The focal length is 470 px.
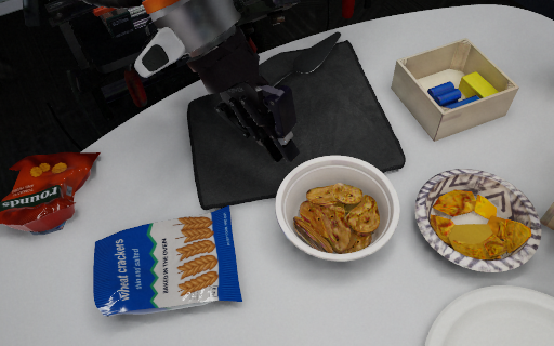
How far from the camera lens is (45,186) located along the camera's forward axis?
673 mm

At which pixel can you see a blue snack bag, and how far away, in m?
(181, 265), 0.591 m

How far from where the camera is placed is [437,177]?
2.092 feet

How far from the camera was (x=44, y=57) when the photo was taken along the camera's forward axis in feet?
6.80

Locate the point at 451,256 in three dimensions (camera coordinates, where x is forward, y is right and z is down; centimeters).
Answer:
(56.9, 21.0, 10.1)

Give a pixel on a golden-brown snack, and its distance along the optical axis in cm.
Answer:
(372,225), 59.8 cm

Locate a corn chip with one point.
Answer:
[472,237]

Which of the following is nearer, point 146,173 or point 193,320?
point 193,320

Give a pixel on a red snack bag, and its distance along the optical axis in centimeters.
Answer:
(43, 191), 66.6 centimeters

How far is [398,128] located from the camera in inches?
29.30

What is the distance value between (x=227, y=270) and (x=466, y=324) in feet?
0.95

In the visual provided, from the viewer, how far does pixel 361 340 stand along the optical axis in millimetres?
552

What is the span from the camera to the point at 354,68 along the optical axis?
2.717 ft

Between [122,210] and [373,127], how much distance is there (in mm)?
400

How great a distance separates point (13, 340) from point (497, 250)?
0.60 meters

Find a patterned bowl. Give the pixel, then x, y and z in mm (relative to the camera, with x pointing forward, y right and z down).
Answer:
(520, 208), at (612, 315, 45)

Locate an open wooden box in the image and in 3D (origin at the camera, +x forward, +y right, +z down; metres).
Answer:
(429, 62), at (0.778, 0.250, -0.182)

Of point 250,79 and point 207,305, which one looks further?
point 207,305

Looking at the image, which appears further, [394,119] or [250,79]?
[394,119]

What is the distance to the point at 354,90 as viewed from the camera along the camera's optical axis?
0.80 meters

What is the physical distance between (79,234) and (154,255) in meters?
0.13

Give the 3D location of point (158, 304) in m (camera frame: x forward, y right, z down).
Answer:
(0.554, -0.139, 0.154)

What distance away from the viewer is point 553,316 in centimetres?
54.8
